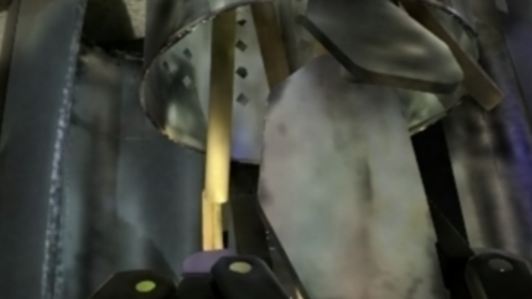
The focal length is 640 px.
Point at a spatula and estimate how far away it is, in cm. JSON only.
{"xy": [389, 270], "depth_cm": 13.7}
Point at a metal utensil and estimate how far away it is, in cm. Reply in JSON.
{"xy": [292, 46], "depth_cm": 26.8}
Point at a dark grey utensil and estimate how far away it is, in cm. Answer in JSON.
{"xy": [351, 37], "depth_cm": 15.6}
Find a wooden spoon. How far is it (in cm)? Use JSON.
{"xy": [223, 46], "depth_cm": 26.1}
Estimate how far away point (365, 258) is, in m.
0.138
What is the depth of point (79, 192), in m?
0.406
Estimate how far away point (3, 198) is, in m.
0.361
